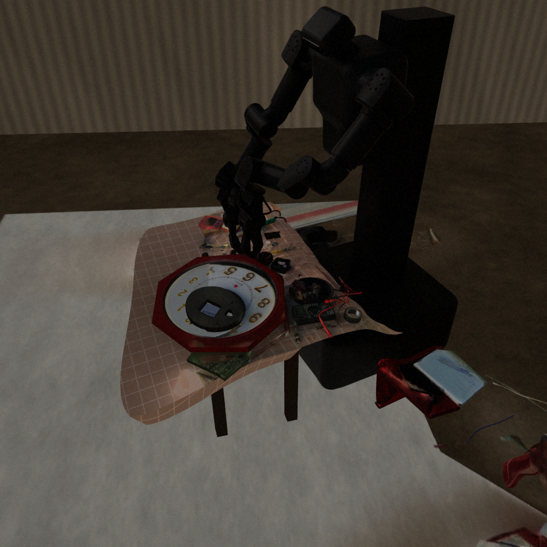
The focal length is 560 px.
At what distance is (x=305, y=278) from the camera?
191.8 cm

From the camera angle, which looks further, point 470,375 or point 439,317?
point 439,317

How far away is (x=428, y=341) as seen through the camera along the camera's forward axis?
7.278ft

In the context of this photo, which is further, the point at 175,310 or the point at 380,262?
the point at 380,262

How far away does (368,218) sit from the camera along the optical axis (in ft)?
6.846

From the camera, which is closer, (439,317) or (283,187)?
(283,187)

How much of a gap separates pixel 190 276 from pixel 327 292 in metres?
0.464

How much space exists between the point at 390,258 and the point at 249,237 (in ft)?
1.908

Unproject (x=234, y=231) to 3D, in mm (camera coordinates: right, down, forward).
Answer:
(-143, -157, 2051)

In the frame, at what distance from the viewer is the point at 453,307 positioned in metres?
2.174

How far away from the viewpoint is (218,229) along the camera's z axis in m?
2.164

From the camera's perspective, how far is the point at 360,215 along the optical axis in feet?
6.977

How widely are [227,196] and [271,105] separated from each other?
372 millimetres

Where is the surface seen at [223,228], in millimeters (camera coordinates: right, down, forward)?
(-198, -179, 2197)

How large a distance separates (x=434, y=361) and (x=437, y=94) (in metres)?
0.899

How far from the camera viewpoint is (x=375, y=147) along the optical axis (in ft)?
5.936

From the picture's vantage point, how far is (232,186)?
208.5cm

